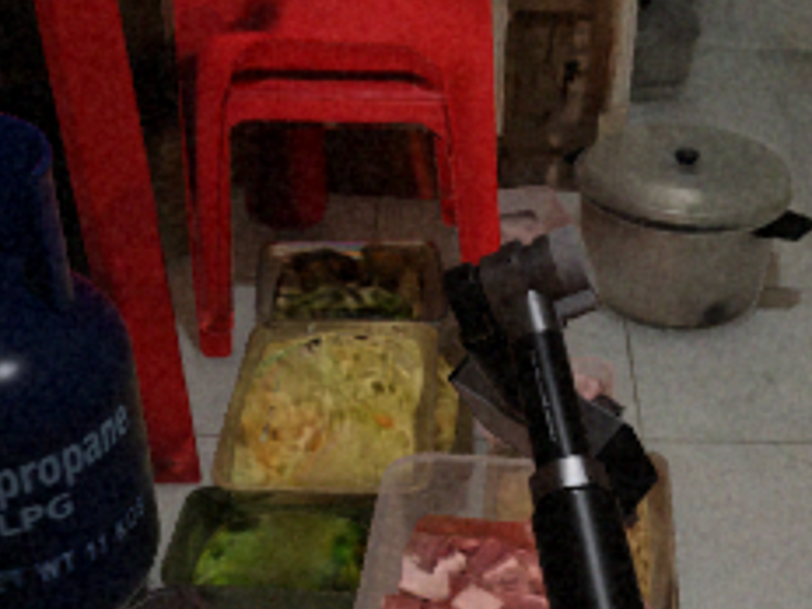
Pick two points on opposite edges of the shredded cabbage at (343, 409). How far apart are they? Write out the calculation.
Real size ≈ 21.7 cm
Edges: (242, 409), (416, 409)
Size in pixels = 416 − 242 = 174 px
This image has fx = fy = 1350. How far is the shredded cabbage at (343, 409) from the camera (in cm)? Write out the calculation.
Distance = focal length × real size / size in pixels = 1350 × 21.7 / 174 = 168.4 cm
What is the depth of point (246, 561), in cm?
156.9
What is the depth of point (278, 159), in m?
2.179
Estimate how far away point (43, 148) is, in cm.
125.8
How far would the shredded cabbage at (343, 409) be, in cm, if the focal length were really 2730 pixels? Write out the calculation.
Distance = focal length × real size / size in pixels = 2730 × 21.7 / 174 = 340.5 cm
